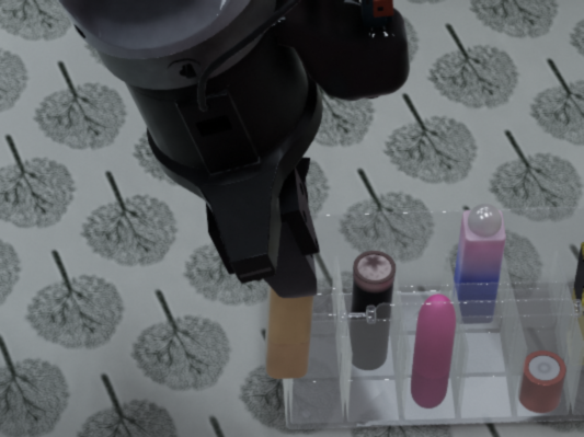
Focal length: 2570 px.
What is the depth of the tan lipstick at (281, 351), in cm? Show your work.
Actual span ≈ 2.0 cm
Opposite edges: (265, 351), (308, 353)
Span in the image = √((308 - 265)² + (353 - 351)²) = 43 px
Distance = focal length · actual span / span in the image = 2570 · 2.0 / 43 = 119.5 cm
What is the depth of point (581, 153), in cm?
142.8
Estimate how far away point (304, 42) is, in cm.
101.0
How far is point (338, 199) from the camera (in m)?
1.40
